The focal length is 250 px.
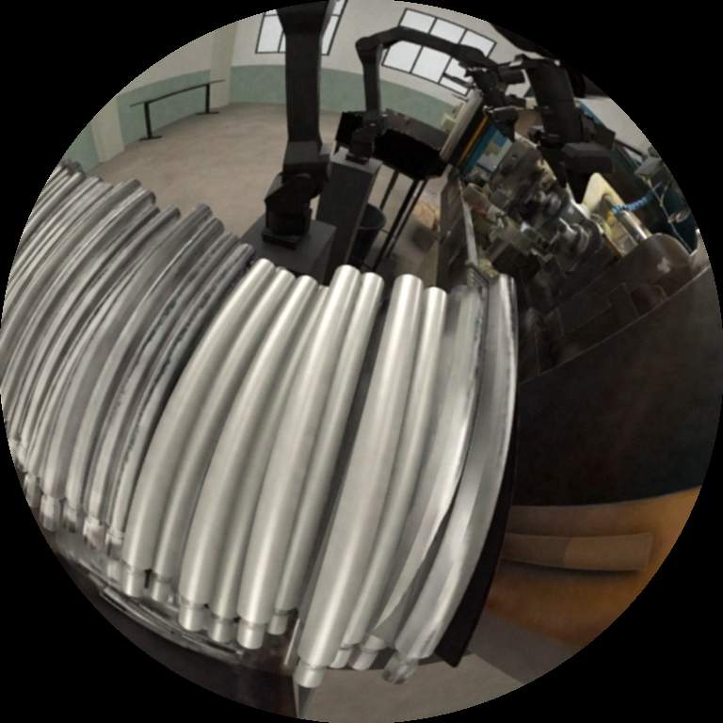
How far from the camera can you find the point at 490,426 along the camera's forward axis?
0.226 feet

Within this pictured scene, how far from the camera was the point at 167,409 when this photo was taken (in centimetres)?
7.2

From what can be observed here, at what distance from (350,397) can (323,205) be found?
0.794 metres

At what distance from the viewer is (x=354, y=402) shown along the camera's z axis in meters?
0.102

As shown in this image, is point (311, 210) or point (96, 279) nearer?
point (96, 279)

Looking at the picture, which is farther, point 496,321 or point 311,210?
point 311,210

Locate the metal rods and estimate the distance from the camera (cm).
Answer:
(481, 498), 5.9 cm

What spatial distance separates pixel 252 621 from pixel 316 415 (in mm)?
82

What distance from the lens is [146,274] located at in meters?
0.073

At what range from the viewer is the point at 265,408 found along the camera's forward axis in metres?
0.090

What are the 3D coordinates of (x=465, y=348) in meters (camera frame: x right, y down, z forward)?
(0.039, -0.005, 0.087)

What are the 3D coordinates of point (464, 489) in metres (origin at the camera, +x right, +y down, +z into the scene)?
(0.031, 0.038, 0.064)

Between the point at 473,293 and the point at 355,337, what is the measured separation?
0.178 ft

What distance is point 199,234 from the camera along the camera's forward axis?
0.096 meters

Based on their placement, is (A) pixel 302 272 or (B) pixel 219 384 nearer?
(B) pixel 219 384

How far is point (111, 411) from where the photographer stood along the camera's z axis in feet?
0.199

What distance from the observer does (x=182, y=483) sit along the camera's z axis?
2.67 inches

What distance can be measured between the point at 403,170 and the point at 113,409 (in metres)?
1.045
